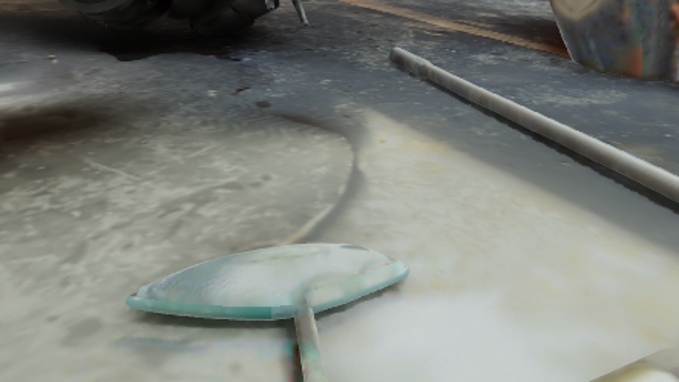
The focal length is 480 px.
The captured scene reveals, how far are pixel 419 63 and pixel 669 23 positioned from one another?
0.667ft

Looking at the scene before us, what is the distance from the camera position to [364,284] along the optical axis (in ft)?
0.455

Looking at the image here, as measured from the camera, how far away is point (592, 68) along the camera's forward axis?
1.315ft

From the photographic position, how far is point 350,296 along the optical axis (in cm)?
13.7

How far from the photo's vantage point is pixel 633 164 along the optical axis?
0.689 feet

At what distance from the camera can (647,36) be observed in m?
0.360

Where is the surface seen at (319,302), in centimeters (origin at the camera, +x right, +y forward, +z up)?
(-0.5, 13.3, -3.1)

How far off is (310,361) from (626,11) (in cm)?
37.6

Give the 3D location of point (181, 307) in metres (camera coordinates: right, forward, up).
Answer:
(-0.041, 0.132, -0.031)

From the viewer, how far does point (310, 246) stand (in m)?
0.146

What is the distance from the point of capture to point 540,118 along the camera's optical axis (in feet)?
0.854

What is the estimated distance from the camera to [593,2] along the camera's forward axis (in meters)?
0.370

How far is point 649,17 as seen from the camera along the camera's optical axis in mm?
355

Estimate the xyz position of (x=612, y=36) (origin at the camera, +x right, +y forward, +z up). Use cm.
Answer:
(22.0, 36.8, 12.4)
